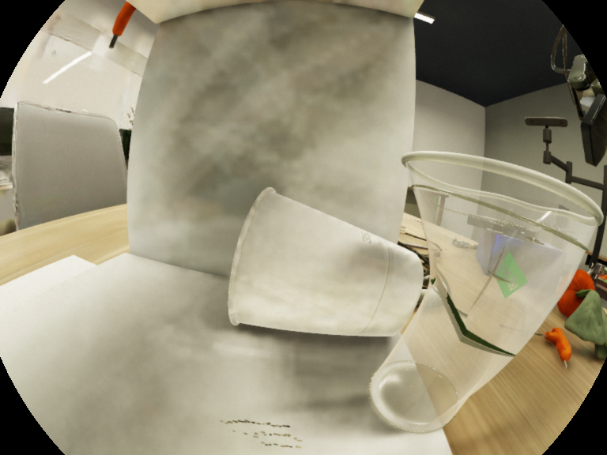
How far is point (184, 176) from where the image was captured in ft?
0.625

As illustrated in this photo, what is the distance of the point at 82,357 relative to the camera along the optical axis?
0.068 meters

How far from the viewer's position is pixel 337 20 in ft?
0.490

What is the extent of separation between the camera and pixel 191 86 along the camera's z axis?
0.564ft

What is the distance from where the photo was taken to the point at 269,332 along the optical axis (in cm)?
13.9

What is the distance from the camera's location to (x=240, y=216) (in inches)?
7.64

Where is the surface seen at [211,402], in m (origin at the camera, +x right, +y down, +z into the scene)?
(-0.042, 0.081, 0.077)

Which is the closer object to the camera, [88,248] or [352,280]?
[352,280]

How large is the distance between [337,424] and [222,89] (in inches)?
9.89

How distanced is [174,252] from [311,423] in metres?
0.200

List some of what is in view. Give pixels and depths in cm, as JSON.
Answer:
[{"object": "white cup", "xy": [321, 252], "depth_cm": 11.6}, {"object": "clear cup", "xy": [531, 254], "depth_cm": 3.1}]

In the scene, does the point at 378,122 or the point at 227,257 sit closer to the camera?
the point at 378,122

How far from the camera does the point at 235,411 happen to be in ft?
0.245

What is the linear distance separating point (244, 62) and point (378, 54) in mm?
121

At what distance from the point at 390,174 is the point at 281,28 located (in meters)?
0.172

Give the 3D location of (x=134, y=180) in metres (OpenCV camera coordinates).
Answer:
(-0.182, -0.051, 0.195)

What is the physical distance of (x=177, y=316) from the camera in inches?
5.29

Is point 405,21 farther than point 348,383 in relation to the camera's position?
Yes
